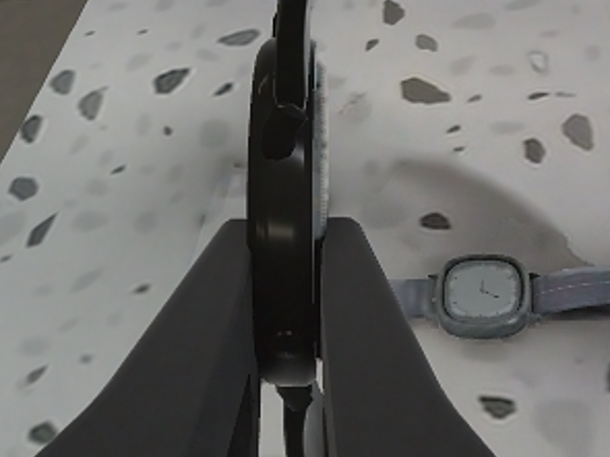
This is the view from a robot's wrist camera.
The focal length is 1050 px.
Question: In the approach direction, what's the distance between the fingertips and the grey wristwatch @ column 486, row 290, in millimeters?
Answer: Still 179 millimeters.

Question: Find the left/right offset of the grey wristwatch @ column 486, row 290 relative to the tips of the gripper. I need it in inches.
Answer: 2.2 inches to the right, more or less.

